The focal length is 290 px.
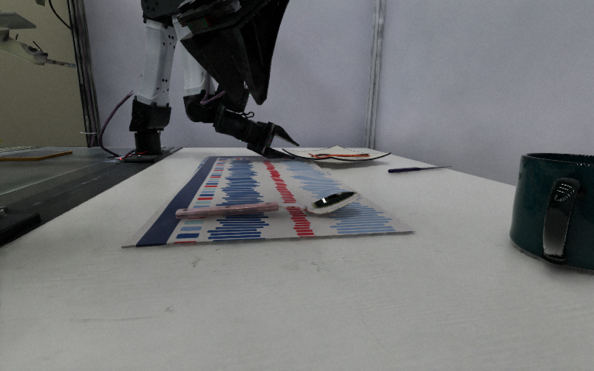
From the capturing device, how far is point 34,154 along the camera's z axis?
0.735m

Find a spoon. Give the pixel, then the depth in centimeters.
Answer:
(336, 200), 36.6 centimeters

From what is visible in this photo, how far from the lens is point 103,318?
0.168 metres

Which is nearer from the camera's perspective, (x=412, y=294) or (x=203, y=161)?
(x=412, y=294)

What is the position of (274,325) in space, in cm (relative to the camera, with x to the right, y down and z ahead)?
(-1.2, 7.9, 16.5)

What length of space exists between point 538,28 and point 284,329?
2.325ft

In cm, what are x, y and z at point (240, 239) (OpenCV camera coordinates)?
(-5.2, 5.1, 27.0)

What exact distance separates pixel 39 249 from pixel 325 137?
41.93 inches

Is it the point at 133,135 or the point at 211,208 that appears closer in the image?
the point at 211,208

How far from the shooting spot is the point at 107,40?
3.312 feet

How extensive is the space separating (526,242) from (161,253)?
1.046 feet

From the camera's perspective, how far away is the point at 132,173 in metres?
0.596

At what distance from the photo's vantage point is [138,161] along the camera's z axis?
71.7cm

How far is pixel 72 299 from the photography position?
0.603 feet

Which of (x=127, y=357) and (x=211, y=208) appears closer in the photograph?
(x=127, y=357)

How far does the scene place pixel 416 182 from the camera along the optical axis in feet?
1.808

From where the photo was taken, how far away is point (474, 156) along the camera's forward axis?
0.705m

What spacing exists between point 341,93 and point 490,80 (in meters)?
0.614
